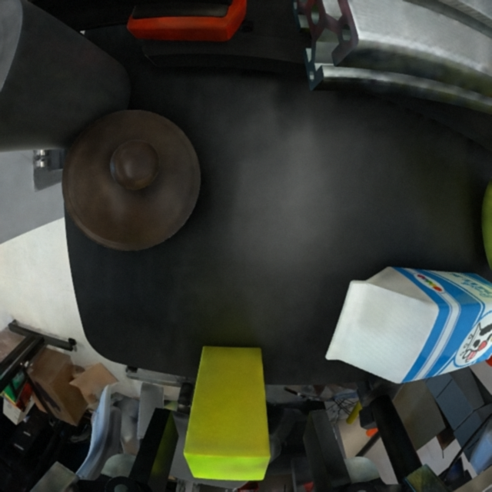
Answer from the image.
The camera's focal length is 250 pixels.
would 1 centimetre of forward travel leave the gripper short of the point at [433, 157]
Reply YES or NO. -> YES.
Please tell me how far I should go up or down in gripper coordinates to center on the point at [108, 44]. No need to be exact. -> 17 centimetres up.
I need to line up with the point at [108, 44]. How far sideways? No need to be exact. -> 6 centimetres to the left.
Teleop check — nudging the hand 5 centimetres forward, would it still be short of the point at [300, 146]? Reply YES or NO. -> NO.
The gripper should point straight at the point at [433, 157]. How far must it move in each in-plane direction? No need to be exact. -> 9 centimetres to the right, then 12 centimetres up.
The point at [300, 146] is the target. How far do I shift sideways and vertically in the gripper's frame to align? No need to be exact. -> 2 centimetres to the right, then 11 centimetres up.
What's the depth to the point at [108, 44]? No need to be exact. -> About 7 centimetres.
